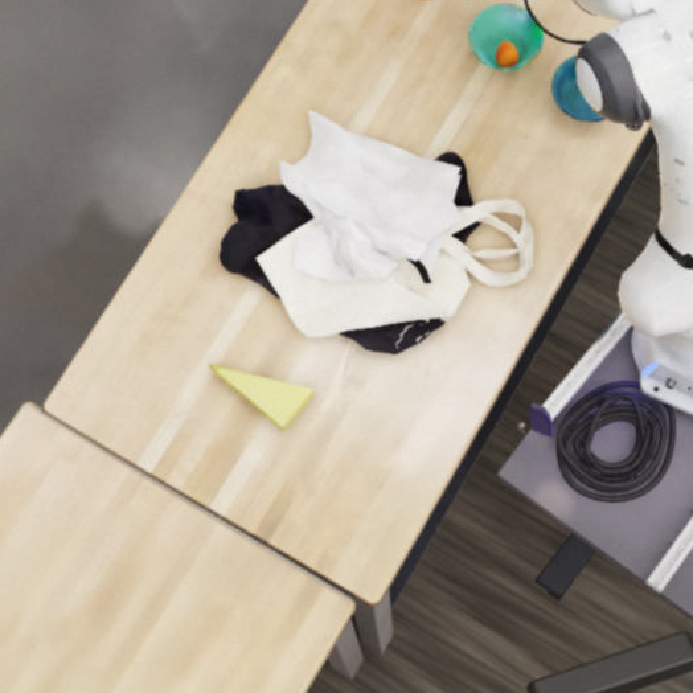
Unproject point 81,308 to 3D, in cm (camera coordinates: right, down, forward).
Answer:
(-60.0, -8.6, 347.0)

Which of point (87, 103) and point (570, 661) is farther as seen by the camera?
point (87, 103)

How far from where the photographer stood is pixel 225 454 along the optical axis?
7.650ft

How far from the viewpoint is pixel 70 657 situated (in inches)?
88.88

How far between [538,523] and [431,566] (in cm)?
24.7

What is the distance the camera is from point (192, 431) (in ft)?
7.688

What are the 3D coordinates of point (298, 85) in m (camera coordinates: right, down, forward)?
(-0.079, -0.428, 2.497)

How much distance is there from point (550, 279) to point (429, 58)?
1.398 ft

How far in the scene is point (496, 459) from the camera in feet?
10.949

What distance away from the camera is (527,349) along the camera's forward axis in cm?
304.2

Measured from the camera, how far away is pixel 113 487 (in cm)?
232.5

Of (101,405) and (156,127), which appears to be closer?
(101,405)

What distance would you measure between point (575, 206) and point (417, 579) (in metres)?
1.127

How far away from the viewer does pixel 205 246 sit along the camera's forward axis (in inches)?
95.49

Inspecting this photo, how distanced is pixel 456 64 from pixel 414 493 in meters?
0.713

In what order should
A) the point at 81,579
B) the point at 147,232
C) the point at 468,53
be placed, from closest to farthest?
the point at 81,579 < the point at 468,53 < the point at 147,232

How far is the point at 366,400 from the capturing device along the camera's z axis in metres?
2.347

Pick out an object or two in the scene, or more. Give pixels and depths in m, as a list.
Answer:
- white tote bag [311,307]: 2.359 m
- white cloth [402,224]: 2.317 m
